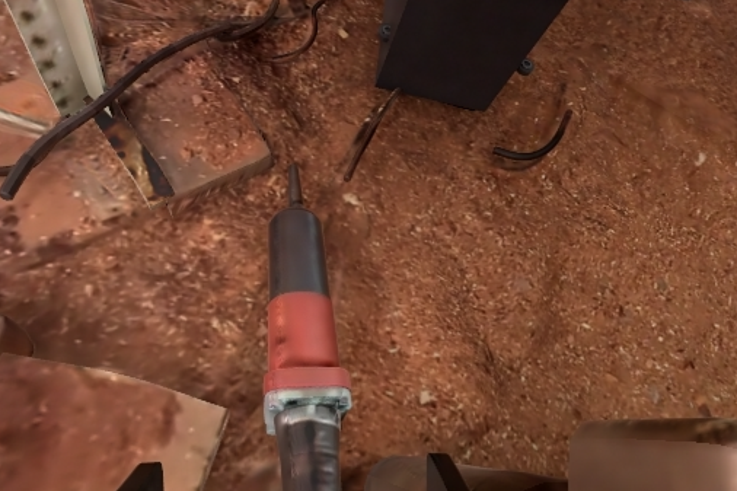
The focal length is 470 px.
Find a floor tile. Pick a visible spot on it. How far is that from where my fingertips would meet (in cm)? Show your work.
Where the fingertips would meet: pixel (297, 471), depth ≈ 15.4 cm
Floor tile: pixel (200, 101), depth ≈ 46.1 cm
Forward = object depth - fingertip depth = 46.1 - 15.4 = 30.7 cm
Right of the fingertips ≈ -11.5 cm
Down from the fingertips ≈ -24.4 cm
Distance = √(forward² + right² + down²) = √(30.7² + (-11.5)² + (-24.4)²) = 40.9 cm
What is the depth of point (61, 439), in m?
0.285
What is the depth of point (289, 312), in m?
0.351
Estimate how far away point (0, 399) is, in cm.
28.7
